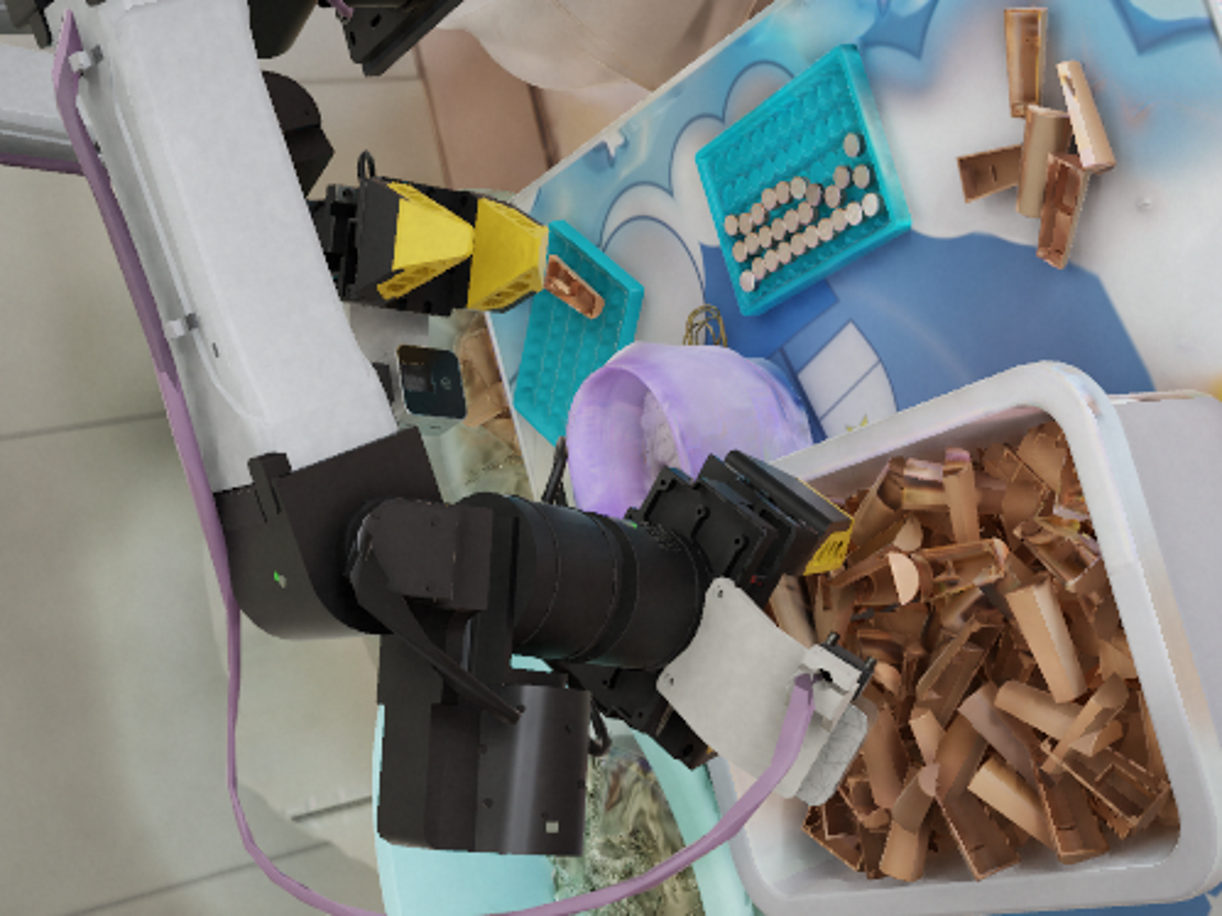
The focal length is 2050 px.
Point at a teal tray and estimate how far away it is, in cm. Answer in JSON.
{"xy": [826, 116], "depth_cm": 100.6}
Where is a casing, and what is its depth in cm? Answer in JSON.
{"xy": [1005, 175], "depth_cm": 91.7}
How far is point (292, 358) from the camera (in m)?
0.691
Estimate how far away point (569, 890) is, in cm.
123.7
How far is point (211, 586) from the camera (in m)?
1.847
